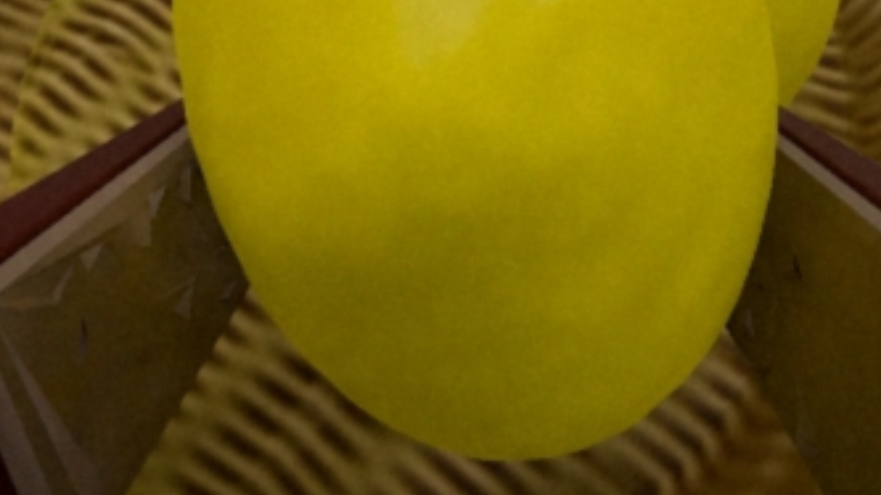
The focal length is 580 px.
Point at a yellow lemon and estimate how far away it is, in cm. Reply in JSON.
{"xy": [451, 38], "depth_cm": 3.5}
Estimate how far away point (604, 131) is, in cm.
3.8
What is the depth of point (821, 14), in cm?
9.1
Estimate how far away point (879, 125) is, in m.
0.126
